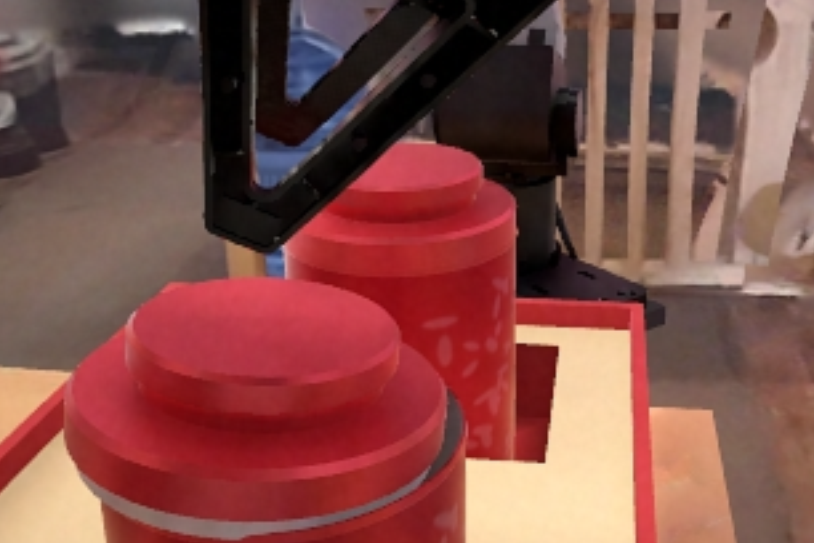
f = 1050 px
To fit around the red lid seen at column 214, row 400, the fingers should spread 91 mm.
